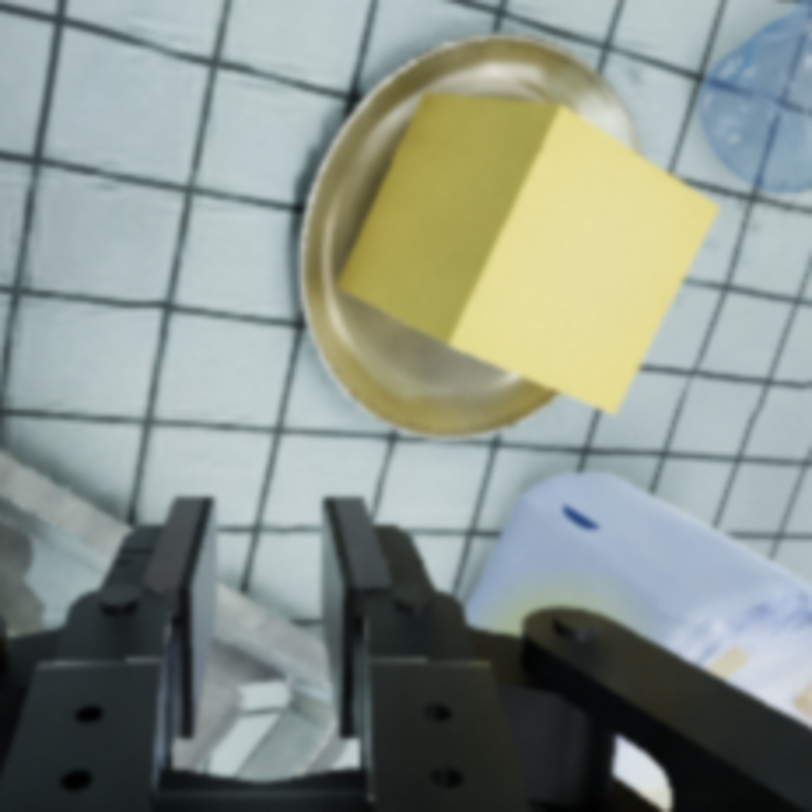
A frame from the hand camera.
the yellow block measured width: 10 centimeters
